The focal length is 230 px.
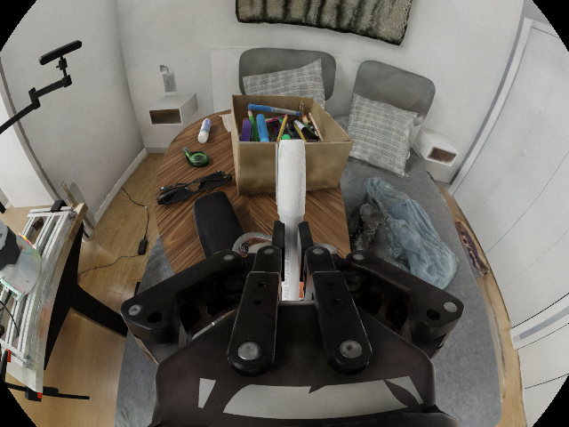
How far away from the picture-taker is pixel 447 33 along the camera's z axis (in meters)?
0.961

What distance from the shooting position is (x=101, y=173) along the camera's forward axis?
137.6 centimetres

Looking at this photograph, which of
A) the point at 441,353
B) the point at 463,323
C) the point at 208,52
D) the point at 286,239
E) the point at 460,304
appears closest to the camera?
the point at 460,304

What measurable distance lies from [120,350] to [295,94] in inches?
66.00

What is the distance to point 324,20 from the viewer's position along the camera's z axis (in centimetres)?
107.8

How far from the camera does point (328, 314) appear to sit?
0.061 m

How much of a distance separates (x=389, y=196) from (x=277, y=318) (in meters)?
1.111

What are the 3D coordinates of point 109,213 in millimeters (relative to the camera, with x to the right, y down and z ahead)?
(-1416, 4, 1445)

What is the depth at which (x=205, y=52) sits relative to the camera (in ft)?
4.277

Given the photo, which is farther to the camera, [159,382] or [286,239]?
[286,239]

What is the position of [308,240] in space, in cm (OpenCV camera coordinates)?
(1.3, 1.5, 12.0)

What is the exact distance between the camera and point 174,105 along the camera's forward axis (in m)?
1.391

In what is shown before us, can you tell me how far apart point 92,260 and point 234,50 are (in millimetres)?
1749

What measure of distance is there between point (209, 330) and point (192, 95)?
1.903m

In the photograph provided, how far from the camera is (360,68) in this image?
1195mm

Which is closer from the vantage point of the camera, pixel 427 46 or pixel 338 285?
pixel 338 285

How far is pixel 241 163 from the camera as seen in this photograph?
0.338 meters

